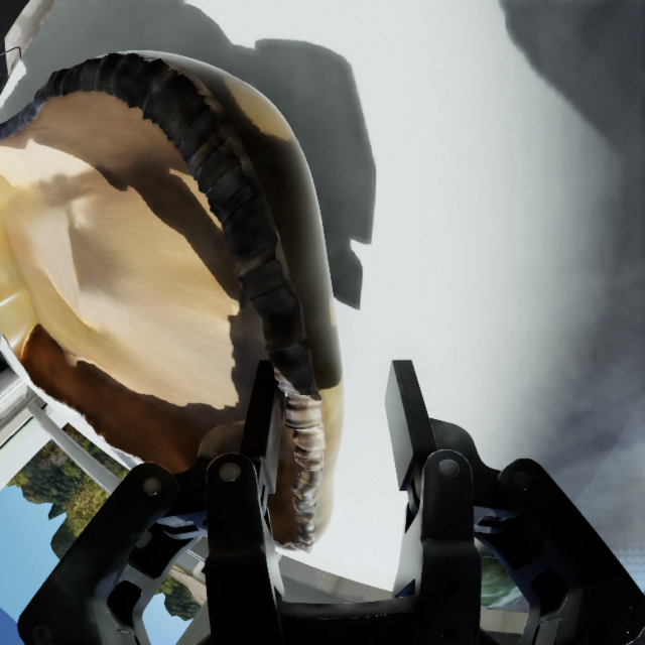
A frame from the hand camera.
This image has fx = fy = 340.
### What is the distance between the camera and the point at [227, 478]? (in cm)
About 6.8 cm.

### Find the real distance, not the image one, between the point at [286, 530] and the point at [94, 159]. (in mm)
About 215 mm.

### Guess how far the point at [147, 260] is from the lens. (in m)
About 0.145 m.

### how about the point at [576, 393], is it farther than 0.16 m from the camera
No.

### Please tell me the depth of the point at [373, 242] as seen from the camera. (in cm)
About 11.3 cm.

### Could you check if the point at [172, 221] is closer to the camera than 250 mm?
Yes.

